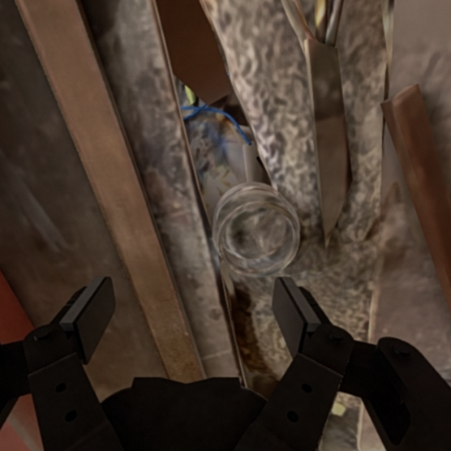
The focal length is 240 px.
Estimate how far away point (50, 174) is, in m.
0.239
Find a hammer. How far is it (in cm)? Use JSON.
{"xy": [429, 191], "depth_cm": 21.7}
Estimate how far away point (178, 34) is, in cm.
36.1
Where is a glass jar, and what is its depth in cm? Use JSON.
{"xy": [250, 197], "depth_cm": 19.4}
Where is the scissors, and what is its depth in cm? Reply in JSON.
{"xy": [335, 159], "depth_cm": 21.4}
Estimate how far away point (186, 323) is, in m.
0.280
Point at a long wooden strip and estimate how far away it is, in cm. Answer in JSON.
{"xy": [112, 188], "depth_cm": 23.1}
